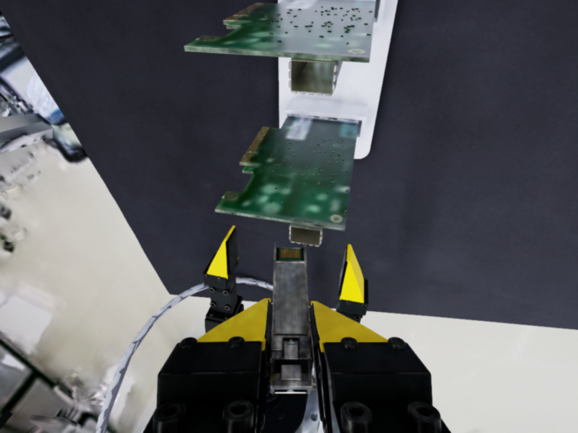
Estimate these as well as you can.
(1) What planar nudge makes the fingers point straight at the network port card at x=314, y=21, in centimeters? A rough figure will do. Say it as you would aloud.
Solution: Right: one centimetre / up: twelve centimetres.
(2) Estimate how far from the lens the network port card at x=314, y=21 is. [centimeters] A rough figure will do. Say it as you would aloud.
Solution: Fourteen centimetres.
